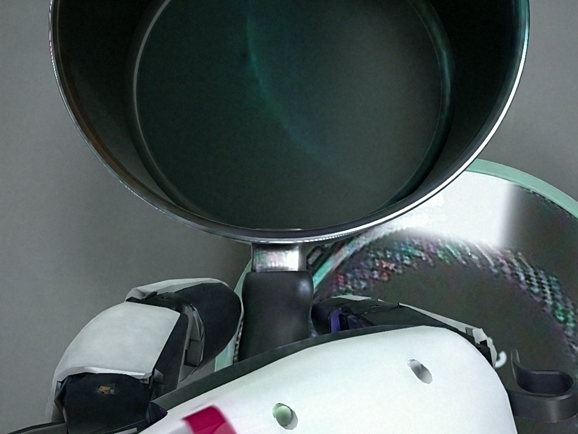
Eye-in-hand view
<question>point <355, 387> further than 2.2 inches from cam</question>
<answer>yep</answer>
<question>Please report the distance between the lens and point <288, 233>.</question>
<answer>~8.4 inches</answer>
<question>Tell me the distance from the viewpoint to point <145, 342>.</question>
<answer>~5.9 inches</answer>
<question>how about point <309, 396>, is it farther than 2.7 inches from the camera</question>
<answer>yep</answer>
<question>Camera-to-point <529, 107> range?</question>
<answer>~16.4 inches</answer>
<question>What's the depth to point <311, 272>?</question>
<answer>~13.0 inches</answer>
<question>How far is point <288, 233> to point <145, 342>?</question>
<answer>~3.1 inches</answer>
